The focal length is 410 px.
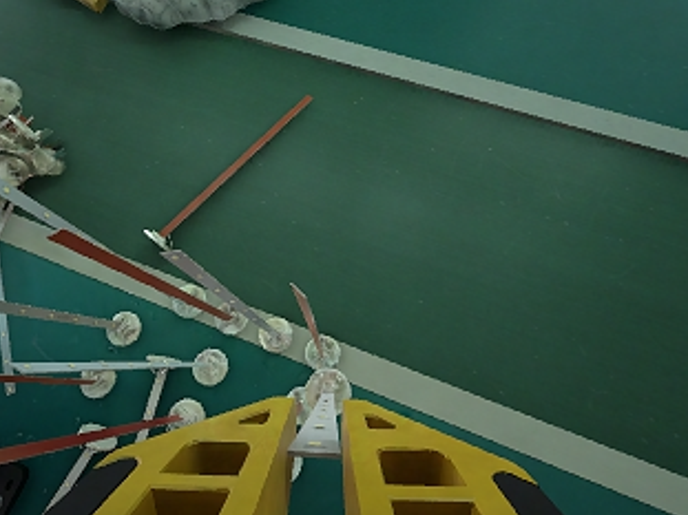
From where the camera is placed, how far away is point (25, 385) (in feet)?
1.52

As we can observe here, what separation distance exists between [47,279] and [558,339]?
62.7 centimetres

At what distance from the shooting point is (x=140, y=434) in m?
0.44

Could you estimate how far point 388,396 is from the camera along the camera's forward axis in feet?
1.52

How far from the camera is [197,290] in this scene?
490 mm

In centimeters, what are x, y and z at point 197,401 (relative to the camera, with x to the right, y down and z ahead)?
(-16.7, 16.0, 46.1)

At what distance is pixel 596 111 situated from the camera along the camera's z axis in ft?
1.86

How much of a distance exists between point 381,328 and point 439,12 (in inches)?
19.34

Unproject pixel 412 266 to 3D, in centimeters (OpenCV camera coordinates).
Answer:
(8.3, 0.8, 51.5)

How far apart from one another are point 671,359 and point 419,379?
286mm

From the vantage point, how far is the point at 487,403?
46.4 centimetres

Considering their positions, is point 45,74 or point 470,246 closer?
point 470,246

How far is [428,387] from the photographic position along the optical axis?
1.533 feet

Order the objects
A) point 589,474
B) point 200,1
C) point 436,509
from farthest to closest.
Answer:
point 200,1 → point 589,474 → point 436,509

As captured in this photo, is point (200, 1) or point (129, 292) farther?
point (200, 1)

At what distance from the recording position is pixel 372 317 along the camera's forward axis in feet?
1.63

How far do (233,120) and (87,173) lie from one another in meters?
0.22
